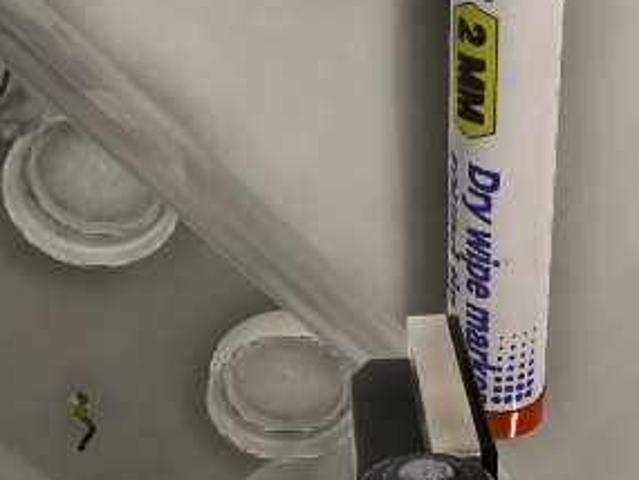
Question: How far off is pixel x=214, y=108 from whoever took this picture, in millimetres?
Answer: 240 millimetres.

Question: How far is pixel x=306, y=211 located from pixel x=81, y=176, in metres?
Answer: 0.04 metres.

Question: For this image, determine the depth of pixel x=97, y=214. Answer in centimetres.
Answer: 25 centimetres.

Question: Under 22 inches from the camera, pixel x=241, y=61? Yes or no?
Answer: Yes.

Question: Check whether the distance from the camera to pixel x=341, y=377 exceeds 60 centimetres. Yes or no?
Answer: No.

